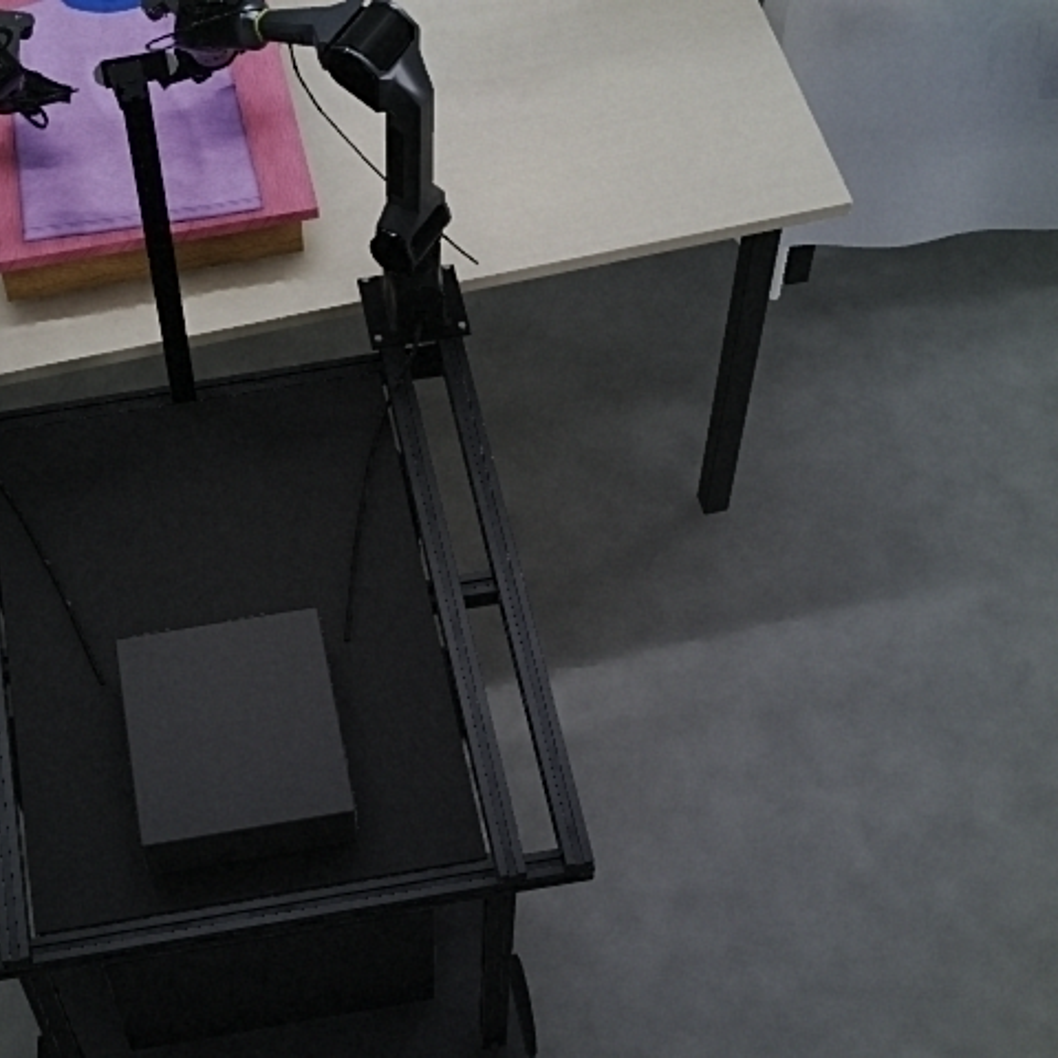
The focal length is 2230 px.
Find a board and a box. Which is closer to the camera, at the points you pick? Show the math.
Board: pixel (18, 276), depth ≈ 280.3 cm
Box: pixel (247, 713), depth ≈ 241.9 cm
Compare the depths: 241.9 < 280.3
Answer: box
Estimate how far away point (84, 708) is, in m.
2.511
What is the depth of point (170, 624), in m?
2.566
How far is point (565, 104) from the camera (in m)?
2.985
